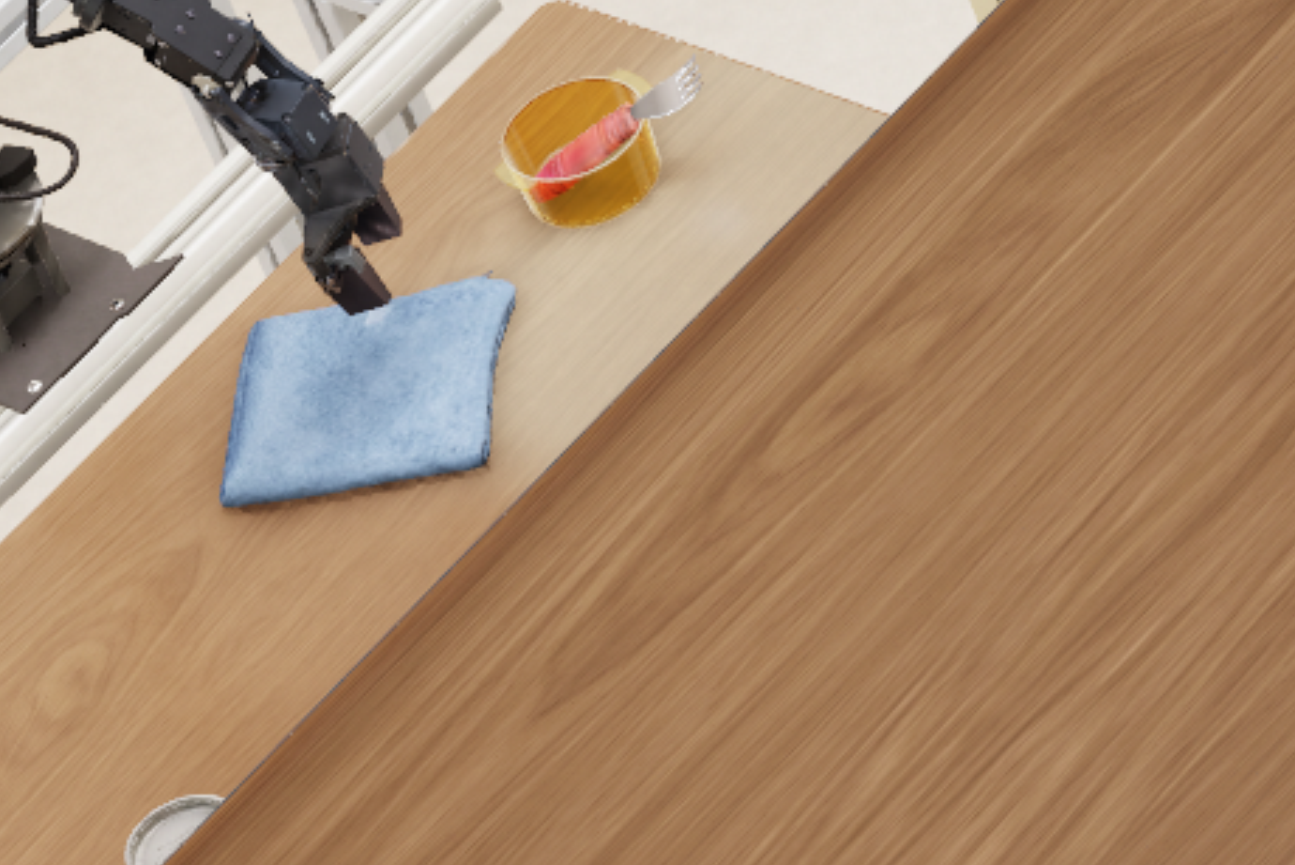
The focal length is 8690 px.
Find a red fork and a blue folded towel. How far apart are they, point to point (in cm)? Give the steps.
Red fork: pixel (671, 91), depth ≈ 481.5 cm
Blue folded towel: pixel (322, 370), depth ≈ 479.6 cm
Difference in the image plane ≈ 24.8 cm
Depth difference = 481.5 - 479.6 = 1.9 cm
Total distance = √(difference in the image plane² + depth difference²) = √(24.8² + 1.9²) = 24.9 cm
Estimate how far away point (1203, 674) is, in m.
4.270
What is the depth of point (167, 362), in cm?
589.4
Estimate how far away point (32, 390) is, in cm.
484.3
